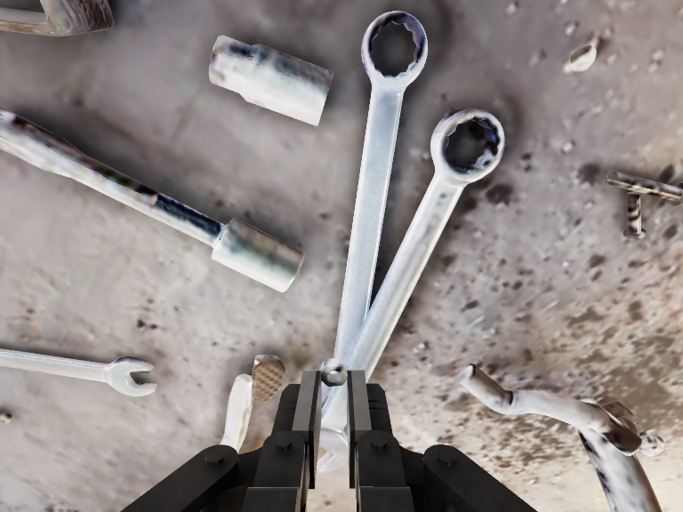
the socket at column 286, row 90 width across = 2.0 centimeters
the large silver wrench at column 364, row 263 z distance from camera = 20.4 centimeters
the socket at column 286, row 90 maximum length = 4.2 centimeters
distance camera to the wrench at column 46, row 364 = 23.9 centimeters
